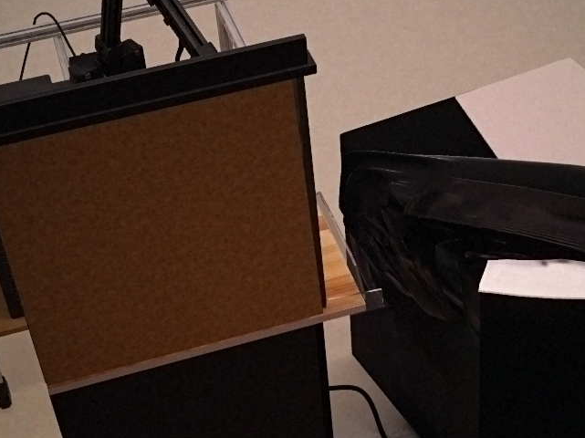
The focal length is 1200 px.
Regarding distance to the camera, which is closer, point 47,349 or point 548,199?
point 47,349

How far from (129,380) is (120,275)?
171 mm

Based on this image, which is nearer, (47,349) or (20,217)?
(20,217)

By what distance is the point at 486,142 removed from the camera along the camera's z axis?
5.815 feet

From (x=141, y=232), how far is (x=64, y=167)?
4.98 inches

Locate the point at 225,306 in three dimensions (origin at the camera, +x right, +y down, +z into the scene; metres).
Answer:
(-0.078, 0.102, 1.407)

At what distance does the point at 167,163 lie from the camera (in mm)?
1251

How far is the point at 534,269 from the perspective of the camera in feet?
5.123

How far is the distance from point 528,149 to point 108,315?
708mm

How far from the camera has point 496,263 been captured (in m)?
1.575

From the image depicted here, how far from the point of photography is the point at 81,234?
4.192 feet

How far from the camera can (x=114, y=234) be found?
129.1cm

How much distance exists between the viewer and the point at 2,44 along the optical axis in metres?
1.977

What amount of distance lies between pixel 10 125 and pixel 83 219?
0.478ft

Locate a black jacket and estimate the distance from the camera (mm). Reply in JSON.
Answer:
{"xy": [479, 213], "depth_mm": 1592}

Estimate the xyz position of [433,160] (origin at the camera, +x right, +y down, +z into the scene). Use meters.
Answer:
(0.200, -0.083, 1.688)

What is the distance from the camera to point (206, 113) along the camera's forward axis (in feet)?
4.019

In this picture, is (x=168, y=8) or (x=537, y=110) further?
(x=537, y=110)
